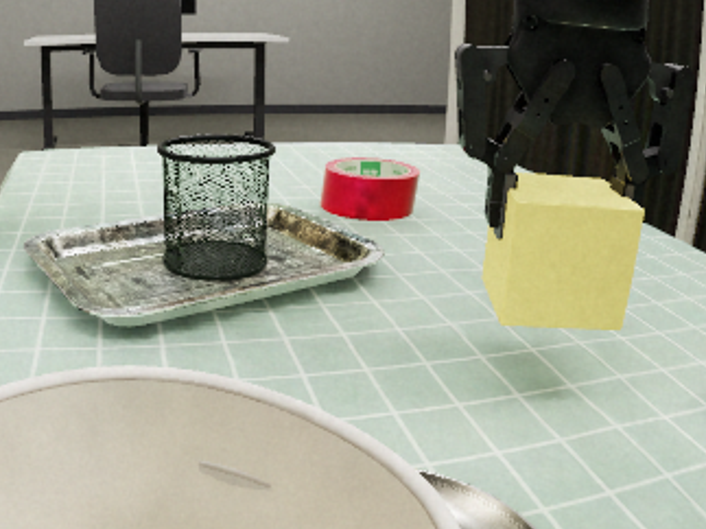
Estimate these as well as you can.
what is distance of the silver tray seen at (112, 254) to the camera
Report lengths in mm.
566
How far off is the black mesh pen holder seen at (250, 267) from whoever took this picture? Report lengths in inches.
21.7
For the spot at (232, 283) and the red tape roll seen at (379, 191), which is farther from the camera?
red tape roll seen at (379, 191)
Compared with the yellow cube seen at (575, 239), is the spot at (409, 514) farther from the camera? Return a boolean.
false
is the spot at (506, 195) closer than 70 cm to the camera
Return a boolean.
true
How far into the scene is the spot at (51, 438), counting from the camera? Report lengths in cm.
9.7
